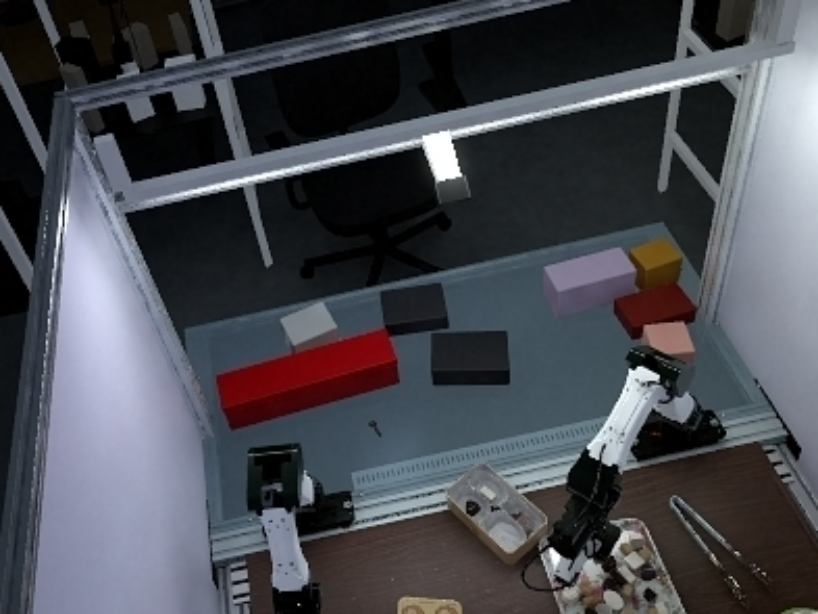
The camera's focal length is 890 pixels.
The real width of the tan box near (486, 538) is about 0.13 m.
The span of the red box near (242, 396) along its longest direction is 0.42 m.
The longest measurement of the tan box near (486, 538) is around 0.20 m.
